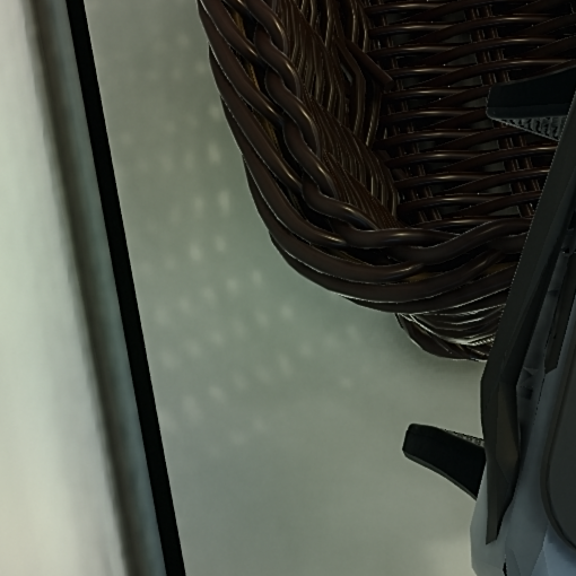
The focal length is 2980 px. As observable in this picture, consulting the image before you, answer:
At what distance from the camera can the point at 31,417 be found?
0.349m

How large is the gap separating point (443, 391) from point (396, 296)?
0.102m

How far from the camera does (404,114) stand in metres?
0.671

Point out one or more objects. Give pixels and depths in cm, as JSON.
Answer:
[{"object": "dark brown woven basket", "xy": [317, 118], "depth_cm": 62.2}]

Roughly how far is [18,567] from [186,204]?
0.413 meters

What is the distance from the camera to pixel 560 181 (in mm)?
421

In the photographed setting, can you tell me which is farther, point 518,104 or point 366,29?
point 366,29

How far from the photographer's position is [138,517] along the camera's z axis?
94.4 cm

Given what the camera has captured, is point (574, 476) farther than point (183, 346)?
No

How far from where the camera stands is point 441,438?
1.784 feet

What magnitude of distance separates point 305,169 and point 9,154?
0.152 meters

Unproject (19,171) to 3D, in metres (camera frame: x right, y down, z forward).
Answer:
(-0.041, -0.018, 0.455)

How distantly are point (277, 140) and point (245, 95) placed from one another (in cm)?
1.1

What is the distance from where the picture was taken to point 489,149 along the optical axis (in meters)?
0.673

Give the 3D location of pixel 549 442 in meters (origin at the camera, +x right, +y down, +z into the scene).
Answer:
(0.036, 0.021, 0.413)

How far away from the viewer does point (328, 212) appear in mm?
569

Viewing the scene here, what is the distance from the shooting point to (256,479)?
65.9cm

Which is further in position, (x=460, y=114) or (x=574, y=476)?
(x=460, y=114)
